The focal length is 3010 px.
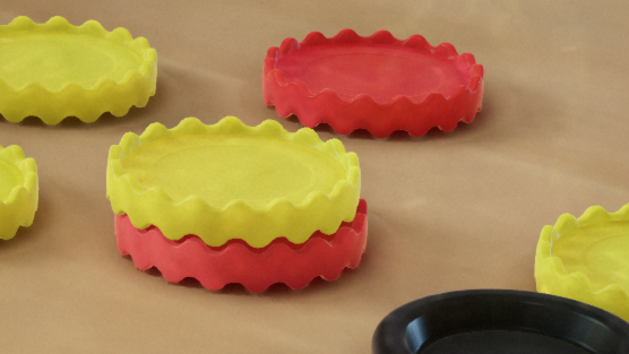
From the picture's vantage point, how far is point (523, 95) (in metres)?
0.438

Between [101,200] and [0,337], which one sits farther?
[101,200]

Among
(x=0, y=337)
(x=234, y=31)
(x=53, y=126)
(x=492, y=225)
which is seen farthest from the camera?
(x=234, y=31)

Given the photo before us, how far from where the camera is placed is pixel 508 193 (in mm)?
400

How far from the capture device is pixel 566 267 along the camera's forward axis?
365 millimetres

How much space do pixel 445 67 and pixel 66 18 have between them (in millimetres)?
63

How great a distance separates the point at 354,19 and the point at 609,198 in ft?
0.264

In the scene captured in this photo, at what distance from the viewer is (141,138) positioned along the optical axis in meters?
0.381

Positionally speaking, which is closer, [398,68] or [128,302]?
[128,302]

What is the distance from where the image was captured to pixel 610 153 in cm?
41.7

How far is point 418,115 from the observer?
41.7 centimetres

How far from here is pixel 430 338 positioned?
0.343 meters

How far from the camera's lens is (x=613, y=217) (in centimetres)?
38.0

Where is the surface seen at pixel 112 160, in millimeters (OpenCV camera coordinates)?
(-25, -2, 370)

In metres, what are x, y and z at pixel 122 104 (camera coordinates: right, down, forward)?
(-0.027, -0.010, 0.418)

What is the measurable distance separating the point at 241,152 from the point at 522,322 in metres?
0.052
